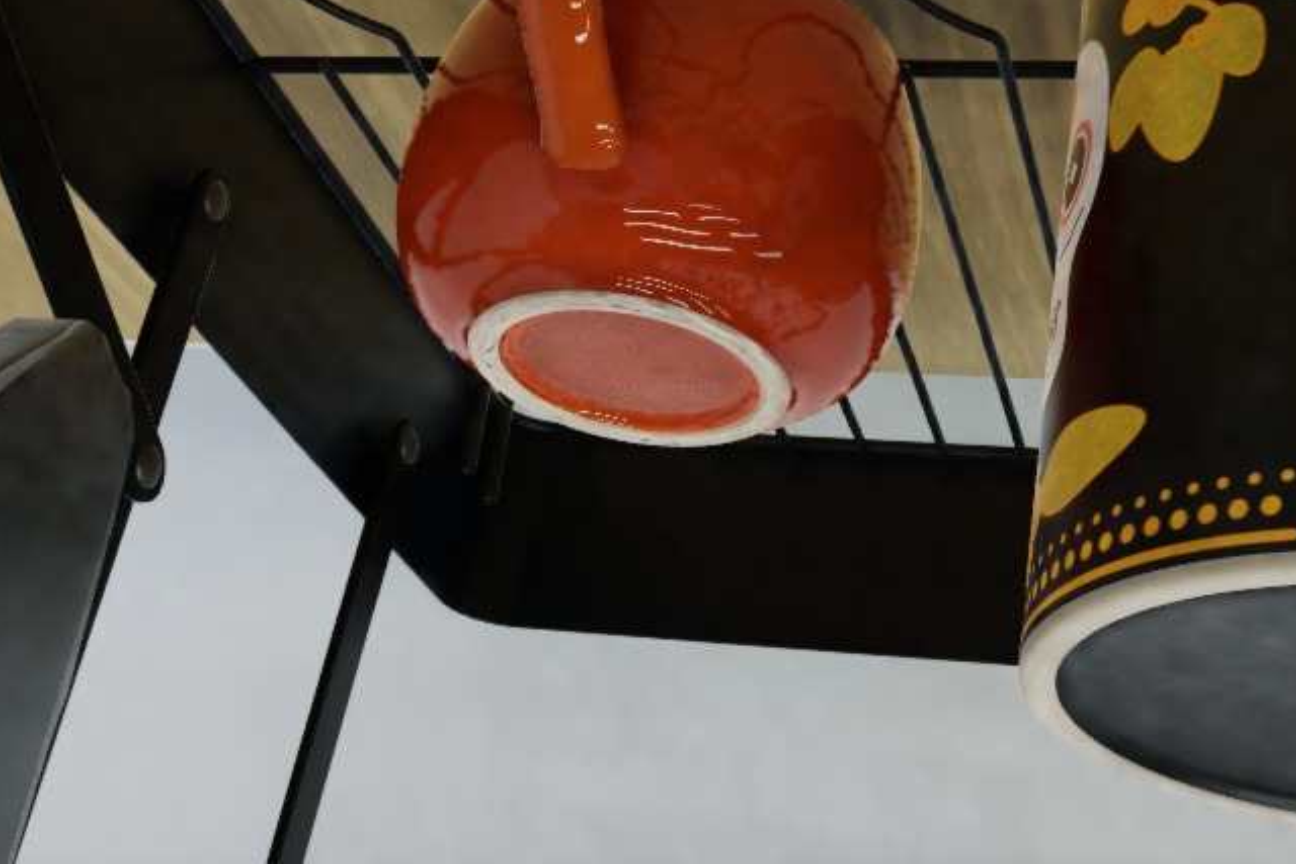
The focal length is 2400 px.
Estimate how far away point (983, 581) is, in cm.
51.8
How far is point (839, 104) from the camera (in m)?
0.363
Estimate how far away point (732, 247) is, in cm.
35.0
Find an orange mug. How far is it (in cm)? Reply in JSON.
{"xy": [606, 120], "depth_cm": 34.3}
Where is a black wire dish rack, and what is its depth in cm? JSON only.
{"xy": [288, 270], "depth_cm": 45.3}
